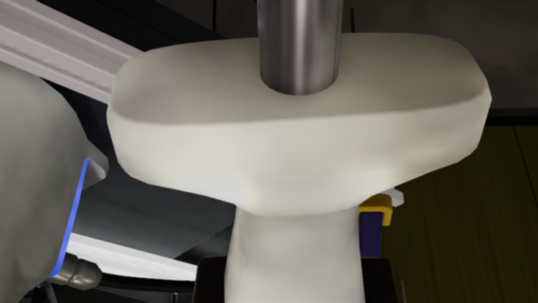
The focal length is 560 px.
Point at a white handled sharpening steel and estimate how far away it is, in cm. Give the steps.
Position in the image: (309, 129)
Endpoints: (115, 151), (472, 151)
Span in the image = 472 - 115 = 357 px
Real span ≈ 4.7 cm
Distance from the camera = focal length * real span / span in the image = 560 * 4.7 / 357 = 7.4 cm
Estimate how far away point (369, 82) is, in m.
0.07
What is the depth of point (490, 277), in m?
1.42
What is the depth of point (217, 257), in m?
0.12
